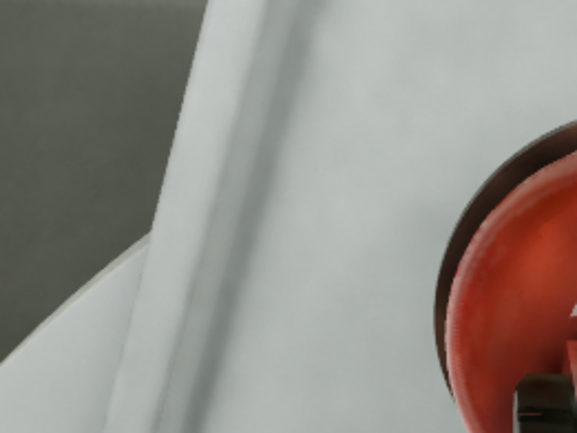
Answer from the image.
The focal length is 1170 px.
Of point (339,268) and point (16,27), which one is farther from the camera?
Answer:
point (16,27)
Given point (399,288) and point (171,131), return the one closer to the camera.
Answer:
point (399,288)
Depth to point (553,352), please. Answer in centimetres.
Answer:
about 16.5 cm
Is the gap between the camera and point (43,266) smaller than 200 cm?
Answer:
yes
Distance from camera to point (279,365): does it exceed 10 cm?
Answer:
yes
